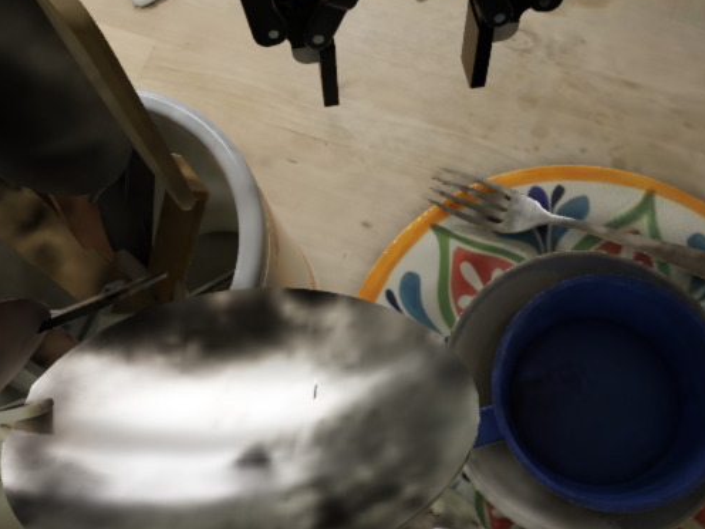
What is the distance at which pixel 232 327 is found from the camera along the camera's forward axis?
17.5 centimetres

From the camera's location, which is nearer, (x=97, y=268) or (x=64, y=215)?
(x=64, y=215)

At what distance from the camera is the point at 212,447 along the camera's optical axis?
0.519 feet

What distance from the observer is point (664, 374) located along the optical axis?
38.3 centimetres

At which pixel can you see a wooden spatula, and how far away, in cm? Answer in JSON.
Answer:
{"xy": [178, 186], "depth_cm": 23.2}

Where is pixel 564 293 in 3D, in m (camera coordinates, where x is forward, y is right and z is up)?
(0.364, 0.105, -0.014)

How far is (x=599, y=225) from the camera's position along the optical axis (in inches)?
16.20

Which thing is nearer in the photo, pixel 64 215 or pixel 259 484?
pixel 259 484

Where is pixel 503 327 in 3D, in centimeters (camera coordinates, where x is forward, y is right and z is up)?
(40.7, 8.4, -3.5)

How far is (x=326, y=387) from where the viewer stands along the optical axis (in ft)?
0.53

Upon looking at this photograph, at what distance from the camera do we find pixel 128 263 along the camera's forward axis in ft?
1.15

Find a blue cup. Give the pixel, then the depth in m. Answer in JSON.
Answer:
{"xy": [616, 415], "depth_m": 0.380}

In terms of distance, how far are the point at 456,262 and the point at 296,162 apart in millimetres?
126

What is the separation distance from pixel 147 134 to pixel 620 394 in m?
0.29

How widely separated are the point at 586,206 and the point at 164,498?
34.3 centimetres

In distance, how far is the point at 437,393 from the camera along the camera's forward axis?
0.15 meters

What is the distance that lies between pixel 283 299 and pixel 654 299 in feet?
0.80

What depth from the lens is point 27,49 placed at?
0.19m

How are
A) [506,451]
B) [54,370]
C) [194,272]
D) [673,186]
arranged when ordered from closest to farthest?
[54,370]
[506,451]
[673,186]
[194,272]

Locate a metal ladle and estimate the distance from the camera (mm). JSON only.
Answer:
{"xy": [202, 444], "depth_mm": 159}
